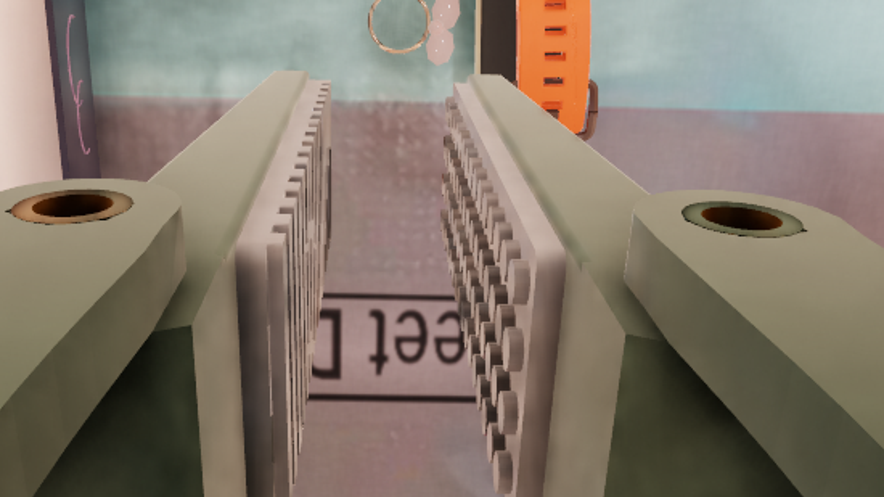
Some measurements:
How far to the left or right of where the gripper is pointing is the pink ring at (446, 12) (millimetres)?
19 to the right

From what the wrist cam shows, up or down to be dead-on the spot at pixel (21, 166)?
down

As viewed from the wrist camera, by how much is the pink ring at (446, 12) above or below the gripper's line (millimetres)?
7 up

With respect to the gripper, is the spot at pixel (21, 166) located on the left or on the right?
left

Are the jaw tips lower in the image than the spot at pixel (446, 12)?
yes

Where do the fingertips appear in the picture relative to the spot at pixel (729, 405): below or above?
above

